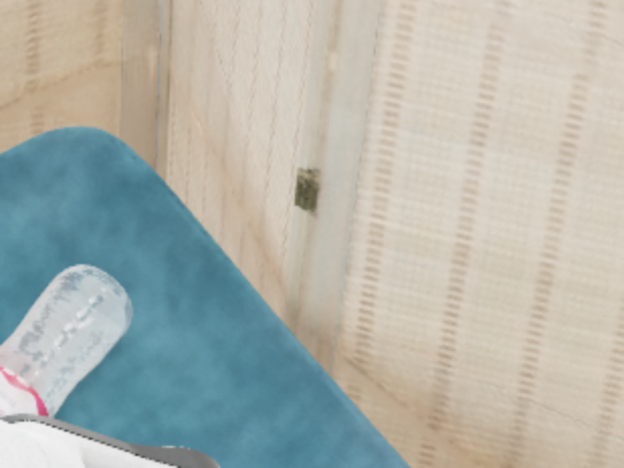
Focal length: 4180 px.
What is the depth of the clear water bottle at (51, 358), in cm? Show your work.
True span ≈ 5.9 cm
Edge pixels: (18, 328), (78, 382)
Span in the image = sqrt((78 - 18)^2 + (382 - 328)^2) = 81 px
Depth = focal length * true span / span in the image = 4180 * 5.9 / 81 = 304.5 cm
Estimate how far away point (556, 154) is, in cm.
296.7
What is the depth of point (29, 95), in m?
3.686
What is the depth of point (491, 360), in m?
3.160
